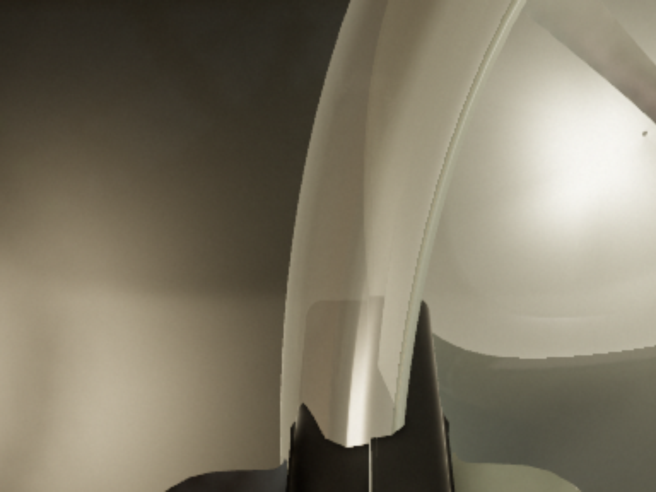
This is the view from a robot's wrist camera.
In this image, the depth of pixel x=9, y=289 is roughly 198 mm.
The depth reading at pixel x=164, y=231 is 198 mm.
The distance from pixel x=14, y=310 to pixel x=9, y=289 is 5 mm.
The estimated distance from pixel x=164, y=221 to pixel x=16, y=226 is 27 mm.
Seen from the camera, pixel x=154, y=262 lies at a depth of 201 mm.
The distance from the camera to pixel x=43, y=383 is 208 mm.
